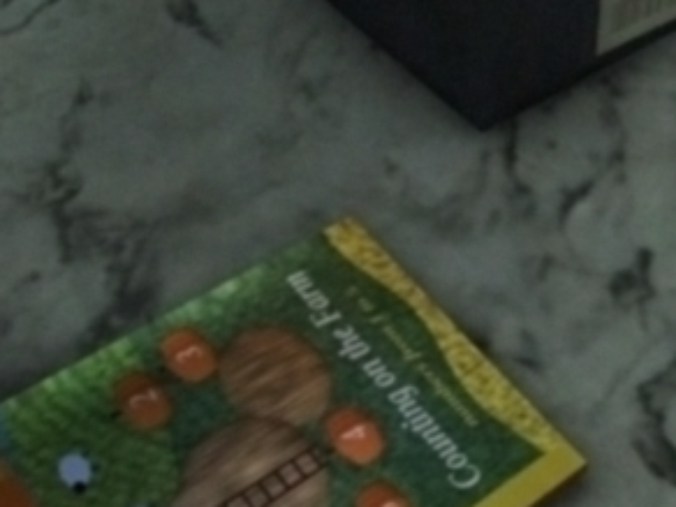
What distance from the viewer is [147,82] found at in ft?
1.51

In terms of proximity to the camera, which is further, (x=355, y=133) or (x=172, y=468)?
(x=355, y=133)

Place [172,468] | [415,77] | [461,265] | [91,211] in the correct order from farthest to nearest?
[415,77] → [91,211] → [461,265] → [172,468]

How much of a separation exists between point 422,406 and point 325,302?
0.05 m

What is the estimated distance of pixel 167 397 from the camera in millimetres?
339

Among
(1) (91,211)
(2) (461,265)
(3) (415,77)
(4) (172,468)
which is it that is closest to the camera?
(4) (172,468)

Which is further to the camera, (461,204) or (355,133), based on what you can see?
(355,133)

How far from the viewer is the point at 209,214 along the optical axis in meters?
0.41

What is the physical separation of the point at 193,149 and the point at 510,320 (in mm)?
153

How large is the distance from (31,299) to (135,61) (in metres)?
0.13

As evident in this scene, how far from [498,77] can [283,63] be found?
0.342 feet

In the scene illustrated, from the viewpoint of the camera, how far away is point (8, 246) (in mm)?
405

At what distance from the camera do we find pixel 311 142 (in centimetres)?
42.9

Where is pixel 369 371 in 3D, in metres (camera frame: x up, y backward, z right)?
(-0.039, -0.340, 0.010)

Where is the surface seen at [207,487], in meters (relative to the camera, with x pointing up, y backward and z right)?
(-0.071, -0.318, -0.039)

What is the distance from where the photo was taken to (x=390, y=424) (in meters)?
0.33

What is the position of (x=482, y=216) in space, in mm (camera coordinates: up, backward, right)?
(14, -394, 56)

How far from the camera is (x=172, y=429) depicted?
1.087 ft

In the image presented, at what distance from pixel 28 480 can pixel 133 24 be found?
0.24 m

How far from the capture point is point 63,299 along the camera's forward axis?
0.39 meters

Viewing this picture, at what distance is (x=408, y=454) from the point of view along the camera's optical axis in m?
0.32

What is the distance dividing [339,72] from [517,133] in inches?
3.34

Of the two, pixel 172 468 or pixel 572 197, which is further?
pixel 572 197
